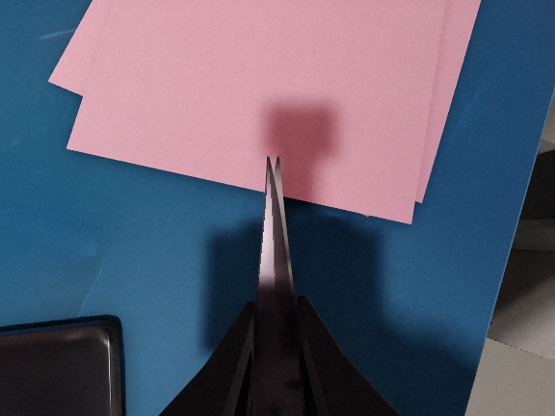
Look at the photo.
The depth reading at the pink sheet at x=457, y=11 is 167 millimetres.
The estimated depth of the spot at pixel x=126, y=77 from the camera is 151 millimetres.
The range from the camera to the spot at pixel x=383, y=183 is 150 millimetres.
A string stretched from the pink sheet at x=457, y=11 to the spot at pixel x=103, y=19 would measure 230 millimetres.
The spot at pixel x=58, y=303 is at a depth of 142 millimetres.
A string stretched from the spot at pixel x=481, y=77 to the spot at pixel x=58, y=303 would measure 298 millimetres.
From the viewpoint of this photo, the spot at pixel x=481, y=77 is 166 millimetres away.
